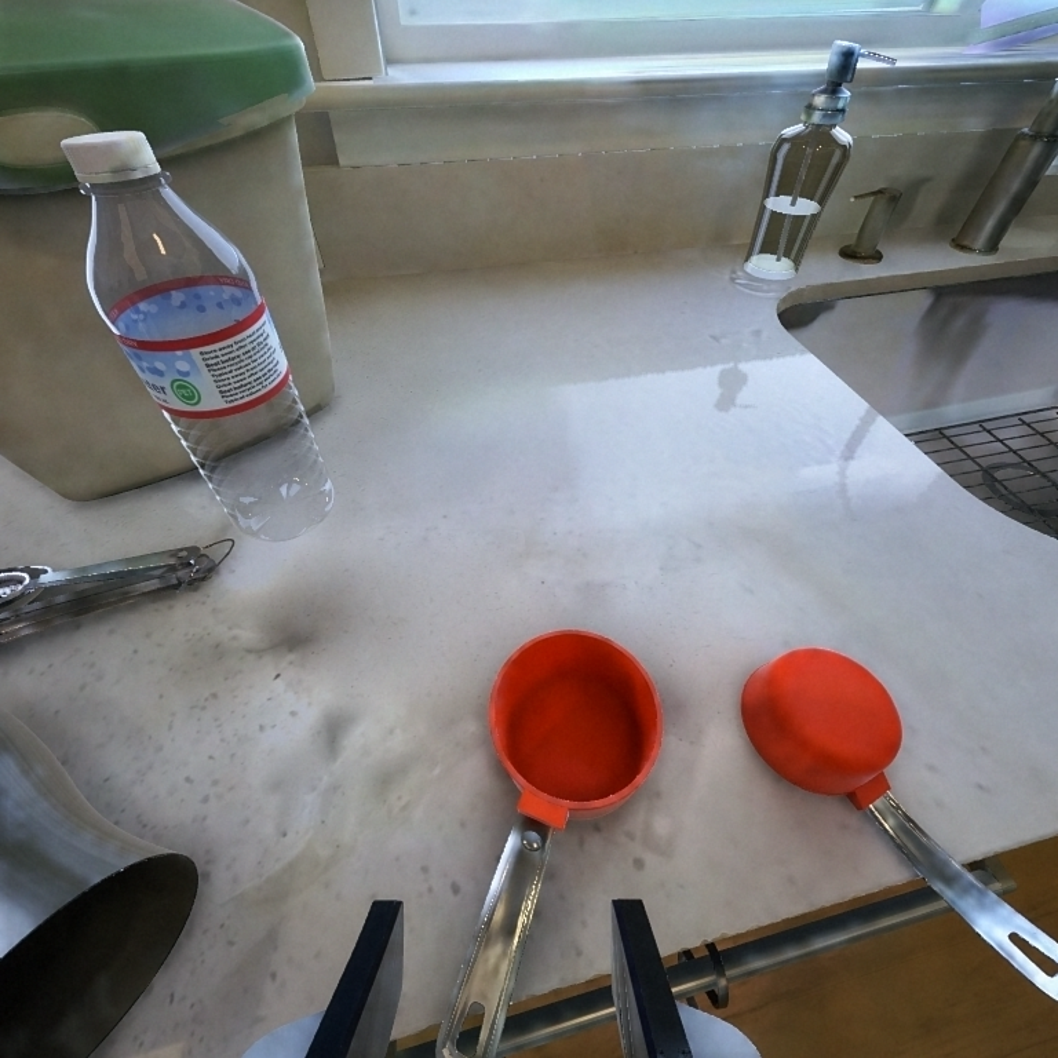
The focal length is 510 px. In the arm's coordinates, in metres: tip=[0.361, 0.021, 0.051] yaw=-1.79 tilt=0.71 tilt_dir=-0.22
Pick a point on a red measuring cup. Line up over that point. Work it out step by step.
Red measuring cup: at (550, 707)
Going straight down, the gripper lands at: (513, 945)
Gap right in the picture ≈ 0.017 m
Gap up in the picture ≈ 0.091 m
Picture right, in the arm's axes = (cos(yaw), sin(yaw)) = (cos(-1.79), sin(-1.79)) = (-0.217, -0.976)
Picture up, in the arm's axes = (-sin(yaw), cos(yaw)) = (0.976, -0.217)
Move = gap right · picture right + gap up · picture up = 0.017 · (-0.217, -0.976) + 0.091 · (0.976, -0.217) = (0.085, -0.036) m
Goal = tip + move = (0.361, 0.021) + (0.085, -0.036) = (0.446, -0.015) m
Length of the move = √(0.085² + (-0.036)²) = 0.092 m
Lined up before the move (within 0.02 m)? 0.092 ≥ 0.02, so no
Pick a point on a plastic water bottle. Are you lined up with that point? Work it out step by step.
Plastic water bottle: at (232, 368)
Going straight down, the gripper lands at: (513, 945)
Gap right in the picture ≈ -0.129 m
Gap up in the picture ≈ 0.202 m
Picture right, in the arm's axes = (cos(yaw), sin(yaw)) = (cos(-1.79), sin(-1.79)) = (-0.217, -0.976)
Picture up, in the arm's axes = (-sin(yaw), cos(yaw)) = (0.976, -0.217)
Move = gap right · picture right + gap up · picture up = -0.129 · (-0.217, -0.976) + 0.202 · (0.976, -0.217) = (0.225, 0.082) m
Goal = tip + move = (0.361, 0.021) + (0.225, 0.082) = (0.586, 0.103) m
Length of the move = √(0.225² + 0.082²) = 0.239 m
Lined up (within 0.02 m)? 0.239 ≥ 0.02, so no
